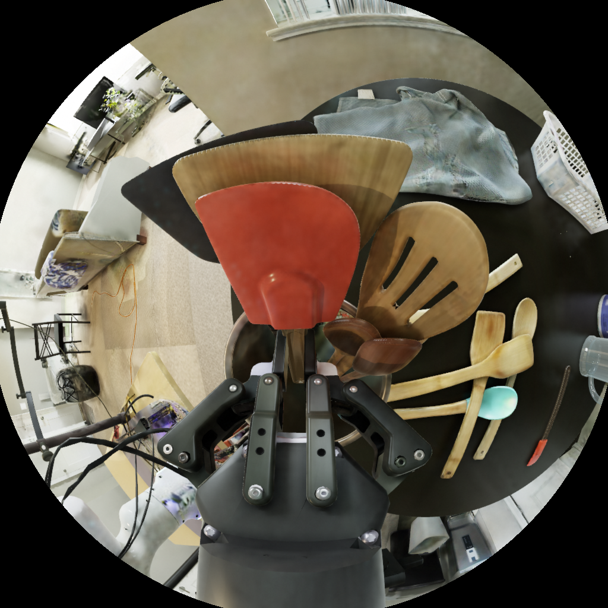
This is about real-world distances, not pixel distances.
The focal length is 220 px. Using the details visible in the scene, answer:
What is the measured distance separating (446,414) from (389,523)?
1650 mm

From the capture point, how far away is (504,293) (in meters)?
0.247

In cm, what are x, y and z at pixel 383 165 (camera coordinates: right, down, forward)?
(2.8, -4.9, 6.2)

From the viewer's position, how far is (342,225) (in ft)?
0.227

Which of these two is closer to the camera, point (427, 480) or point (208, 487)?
point (208, 487)

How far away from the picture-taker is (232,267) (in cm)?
8.5

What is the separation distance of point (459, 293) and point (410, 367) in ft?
0.835

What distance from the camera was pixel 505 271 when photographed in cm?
24.0

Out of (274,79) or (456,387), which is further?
(274,79)

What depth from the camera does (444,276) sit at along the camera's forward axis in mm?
79

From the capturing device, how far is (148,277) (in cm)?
144.0

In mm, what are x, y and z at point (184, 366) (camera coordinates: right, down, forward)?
(-838, 435, 1317)

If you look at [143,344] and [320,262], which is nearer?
[320,262]

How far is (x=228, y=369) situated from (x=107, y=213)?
5.927ft

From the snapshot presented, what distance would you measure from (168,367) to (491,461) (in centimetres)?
179.7

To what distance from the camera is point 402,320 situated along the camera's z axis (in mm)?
119

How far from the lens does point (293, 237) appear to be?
0.239ft
